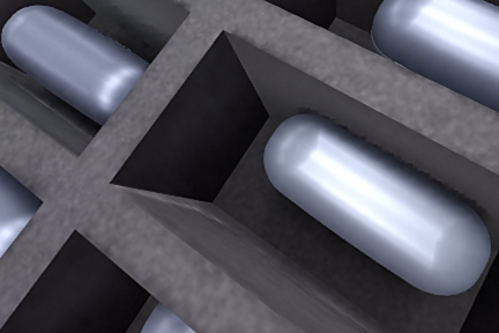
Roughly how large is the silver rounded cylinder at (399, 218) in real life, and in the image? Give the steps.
Actual size ≈ 5.4 cm
Endpoints: (273, 134), (481, 272)
Size in pixels = √((481 - 273)² + (272 - 134)²) = 250 px
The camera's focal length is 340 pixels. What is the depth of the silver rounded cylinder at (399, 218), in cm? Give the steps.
Depth = focal length × actual size / size in pixels = 340 × 5.4 / 250 = 7.3 cm
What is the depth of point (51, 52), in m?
0.096
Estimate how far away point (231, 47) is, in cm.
8.1
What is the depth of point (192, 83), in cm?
7.4
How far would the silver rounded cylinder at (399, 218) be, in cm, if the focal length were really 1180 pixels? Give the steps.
Depth = focal length × actual size / size in pixels = 1180 × 5.4 / 250 = 25.5 cm
